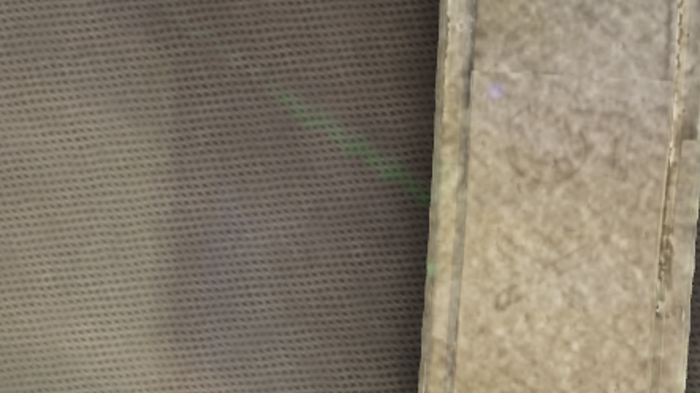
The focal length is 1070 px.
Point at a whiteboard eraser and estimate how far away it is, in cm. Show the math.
Position in the image: (529, 151)
Opposite edges: (427, 261), (693, 276)
Span in pixels = √((693 − 427)² + (276 − 261)²) = 266 px
True span ≈ 5.0 cm
Depth = focal length × true span / span in pixels = 1070 × 5.0 / 266 = 20.1 cm
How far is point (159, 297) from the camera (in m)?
0.240
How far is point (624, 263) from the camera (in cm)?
20.2
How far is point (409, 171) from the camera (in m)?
0.234
